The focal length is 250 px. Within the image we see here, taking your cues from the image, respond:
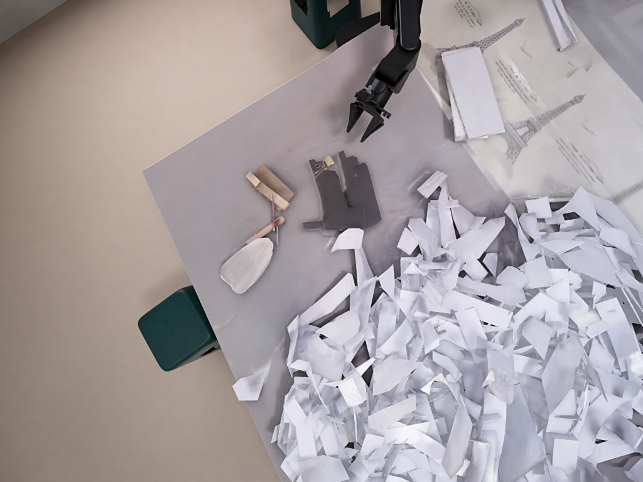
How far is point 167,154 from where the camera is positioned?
1.706 m

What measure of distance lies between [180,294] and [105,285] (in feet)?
3.212

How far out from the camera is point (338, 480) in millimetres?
588

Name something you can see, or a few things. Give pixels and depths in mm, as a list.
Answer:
- dark grey cutout (357, 188): 800 mm
- white paper scrap (478, 239): 716 mm
- folded white paper (470, 98): 738 mm

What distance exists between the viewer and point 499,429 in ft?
1.989

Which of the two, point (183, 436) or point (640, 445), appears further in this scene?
point (183, 436)

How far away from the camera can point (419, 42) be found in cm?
61.8

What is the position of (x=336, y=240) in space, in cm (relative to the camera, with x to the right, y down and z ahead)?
(4.5, -0.1, 76.7)

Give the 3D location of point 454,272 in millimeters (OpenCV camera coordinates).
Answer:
(336, 79, 638)

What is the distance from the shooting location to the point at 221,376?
1.520m

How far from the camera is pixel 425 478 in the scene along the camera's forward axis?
0.629 m

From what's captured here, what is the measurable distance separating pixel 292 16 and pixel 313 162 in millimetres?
1489

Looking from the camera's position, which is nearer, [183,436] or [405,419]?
[405,419]

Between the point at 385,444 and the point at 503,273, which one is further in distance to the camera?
the point at 503,273

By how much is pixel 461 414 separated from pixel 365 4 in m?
2.207

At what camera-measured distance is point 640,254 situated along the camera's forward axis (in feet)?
2.068

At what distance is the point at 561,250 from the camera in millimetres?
567

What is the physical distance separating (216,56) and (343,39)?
93.5 cm
